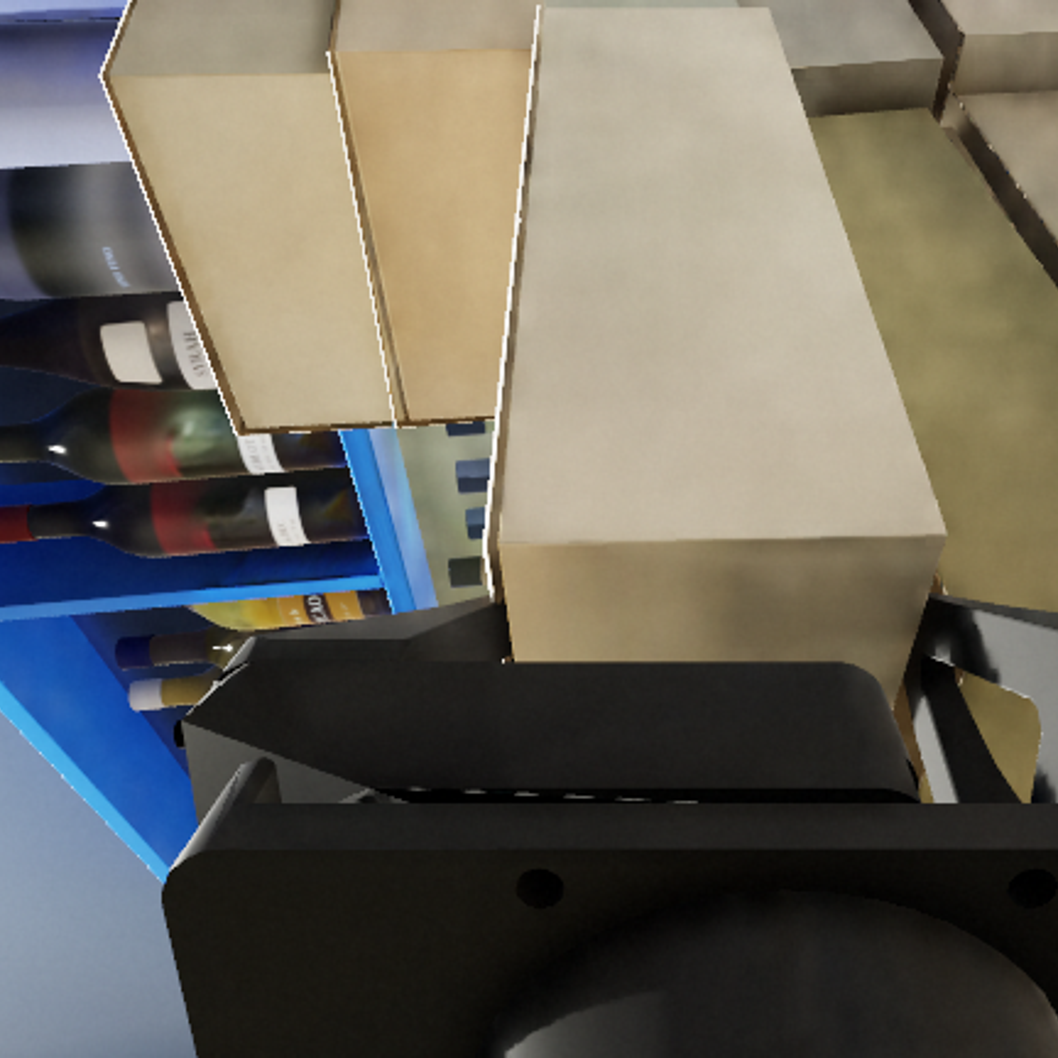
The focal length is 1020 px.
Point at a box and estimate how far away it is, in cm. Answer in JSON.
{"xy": [806, 513], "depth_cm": 15.6}
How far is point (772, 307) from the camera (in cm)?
19.4
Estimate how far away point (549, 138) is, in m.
0.243
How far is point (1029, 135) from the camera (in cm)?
34.0
